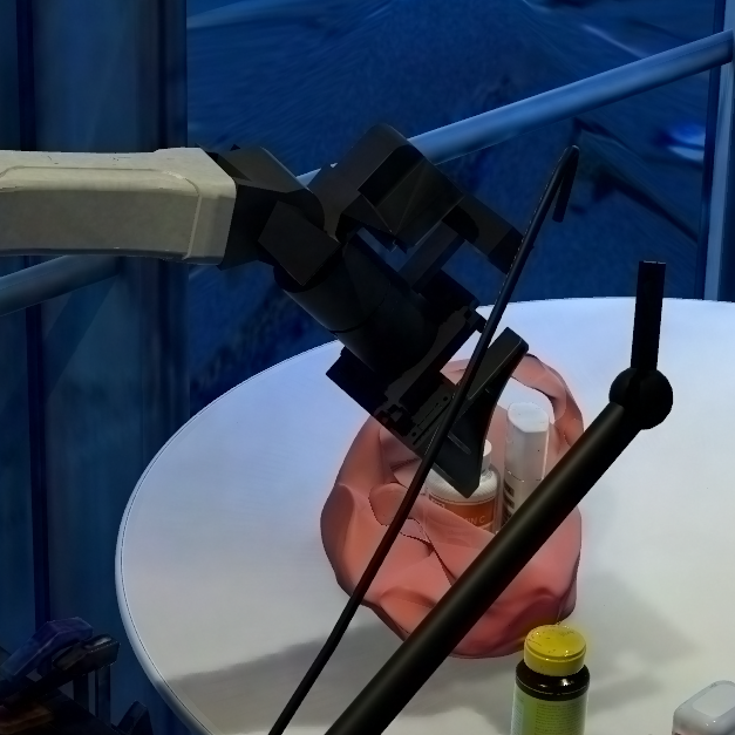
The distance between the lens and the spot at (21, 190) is 2.00 m.
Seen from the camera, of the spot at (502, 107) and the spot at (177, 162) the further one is the spot at (502, 107).
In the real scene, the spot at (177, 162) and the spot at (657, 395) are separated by 0.42 m, point to point.
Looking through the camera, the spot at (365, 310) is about 2.15 m away.
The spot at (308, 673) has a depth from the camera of 1.69 m.
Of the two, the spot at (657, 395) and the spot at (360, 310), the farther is the spot at (360, 310).
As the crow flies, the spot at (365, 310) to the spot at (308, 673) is 0.49 m.
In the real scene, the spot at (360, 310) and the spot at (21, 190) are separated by 0.25 m, point to point.
